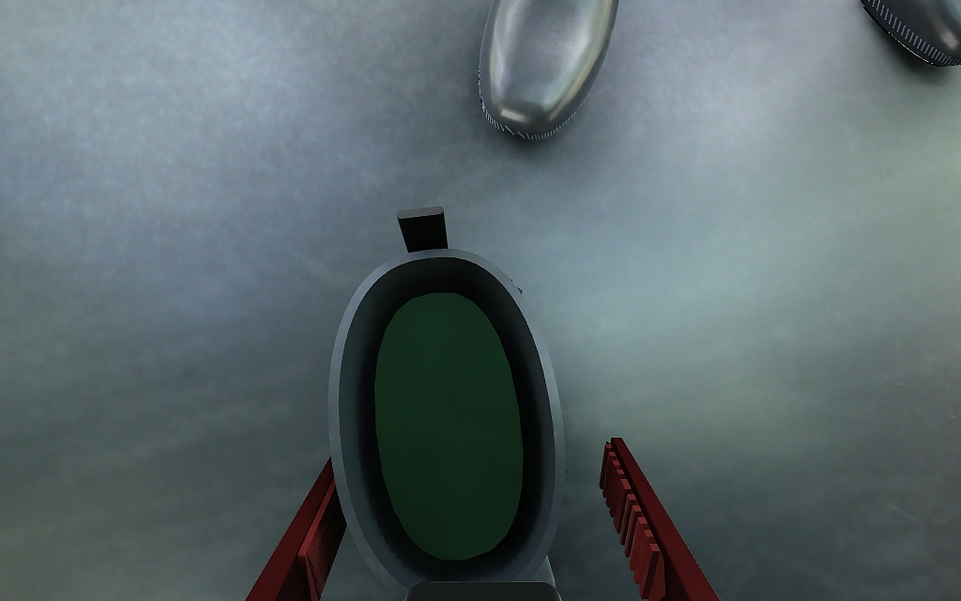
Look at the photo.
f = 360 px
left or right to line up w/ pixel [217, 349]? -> left
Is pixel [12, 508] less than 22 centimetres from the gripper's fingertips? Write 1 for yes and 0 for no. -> 0
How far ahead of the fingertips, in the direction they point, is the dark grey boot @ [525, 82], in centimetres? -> 14.2
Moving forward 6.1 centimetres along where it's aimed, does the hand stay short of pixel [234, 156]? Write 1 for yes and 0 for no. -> 1
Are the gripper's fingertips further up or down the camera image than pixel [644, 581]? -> up
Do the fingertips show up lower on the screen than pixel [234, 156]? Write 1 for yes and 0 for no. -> 1
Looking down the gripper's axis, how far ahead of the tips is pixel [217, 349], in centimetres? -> 9.2
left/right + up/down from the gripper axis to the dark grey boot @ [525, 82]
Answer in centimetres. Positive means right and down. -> +2.6, -15.4
